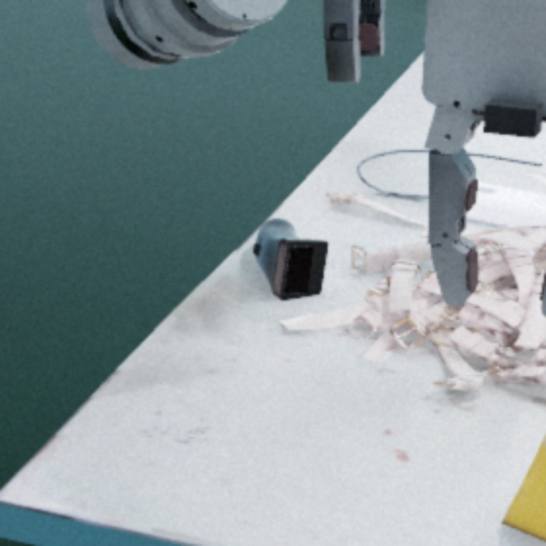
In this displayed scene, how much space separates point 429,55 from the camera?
1576 mm

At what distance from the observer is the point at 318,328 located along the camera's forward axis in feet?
5.814

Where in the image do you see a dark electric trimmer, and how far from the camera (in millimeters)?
(281, 254), 1826 millimeters

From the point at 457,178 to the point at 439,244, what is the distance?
2.37 inches

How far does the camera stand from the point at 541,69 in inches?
61.01

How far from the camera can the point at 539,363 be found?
1.697 metres

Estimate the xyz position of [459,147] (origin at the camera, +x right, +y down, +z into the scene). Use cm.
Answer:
(14.7, -9.9, 159.2)

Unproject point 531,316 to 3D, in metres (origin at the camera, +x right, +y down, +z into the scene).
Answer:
(0.224, 0.038, 1.749)

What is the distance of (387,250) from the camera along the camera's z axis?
192.2 cm

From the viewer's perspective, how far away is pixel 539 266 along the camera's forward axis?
1.862m

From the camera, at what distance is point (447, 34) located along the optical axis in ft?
5.138

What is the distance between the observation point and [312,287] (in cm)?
185.2

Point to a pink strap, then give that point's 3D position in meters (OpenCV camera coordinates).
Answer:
(420, 254), at (0.141, -0.018, 1.931)
